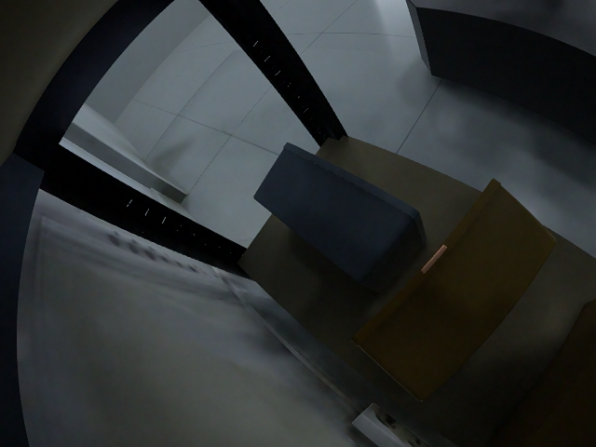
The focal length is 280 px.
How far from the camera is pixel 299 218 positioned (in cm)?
32.9

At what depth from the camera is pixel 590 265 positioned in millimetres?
206

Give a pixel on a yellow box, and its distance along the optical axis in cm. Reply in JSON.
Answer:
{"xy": [452, 324], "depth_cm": 20.4}

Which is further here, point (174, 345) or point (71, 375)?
point (174, 345)

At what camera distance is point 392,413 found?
1.135ft

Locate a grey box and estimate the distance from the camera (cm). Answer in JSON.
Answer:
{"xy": [331, 210], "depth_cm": 30.9}

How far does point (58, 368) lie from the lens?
106 mm

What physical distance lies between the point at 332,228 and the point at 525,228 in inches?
8.05

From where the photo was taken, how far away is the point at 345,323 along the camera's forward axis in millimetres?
354

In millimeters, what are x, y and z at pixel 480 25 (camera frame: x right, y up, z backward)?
(358, 389, -356)

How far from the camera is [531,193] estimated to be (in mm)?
410

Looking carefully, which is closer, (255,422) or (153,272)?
(255,422)

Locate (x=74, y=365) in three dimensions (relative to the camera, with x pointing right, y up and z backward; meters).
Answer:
(-0.145, -0.092, -0.120)

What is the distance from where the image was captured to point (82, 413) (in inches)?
3.71

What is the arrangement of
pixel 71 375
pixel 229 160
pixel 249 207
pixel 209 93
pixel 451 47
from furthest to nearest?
pixel 209 93
pixel 229 160
pixel 249 207
pixel 451 47
pixel 71 375

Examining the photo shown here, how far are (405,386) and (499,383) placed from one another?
0.497 ft

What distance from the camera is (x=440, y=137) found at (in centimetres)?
55.7

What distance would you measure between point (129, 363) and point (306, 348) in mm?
322

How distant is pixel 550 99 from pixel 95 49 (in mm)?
753
